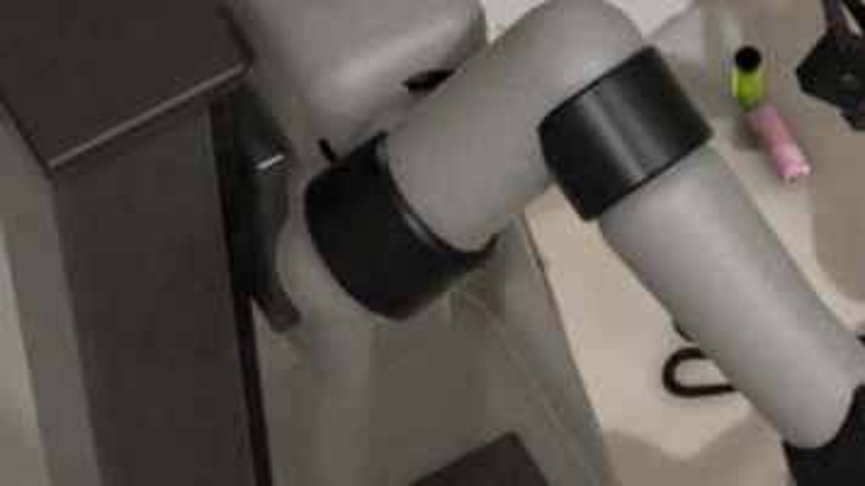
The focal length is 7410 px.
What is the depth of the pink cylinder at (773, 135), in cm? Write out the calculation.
Physical size ≈ 5.2 cm
Opposite edges: (757, 107), (799, 179)
Apparent size = √((799 - 757)² + (179 - 107)²) = 83 px
Distance = focal length × physical size / apparent size = 7410 × 5.2 / 83 = 464.2 cm
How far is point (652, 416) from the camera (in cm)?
450.1
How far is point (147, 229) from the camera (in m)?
4.17
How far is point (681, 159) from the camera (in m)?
4.01
